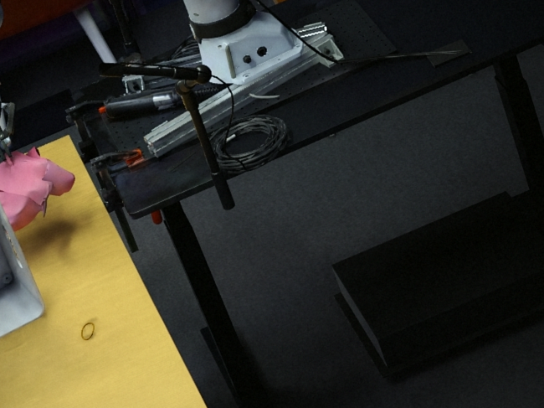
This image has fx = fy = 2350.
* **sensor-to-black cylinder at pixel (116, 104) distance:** 5.00 metres
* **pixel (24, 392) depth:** 4.34 metres
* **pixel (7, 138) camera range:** 4.67 metres
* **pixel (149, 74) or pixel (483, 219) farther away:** pixel (483, 219)
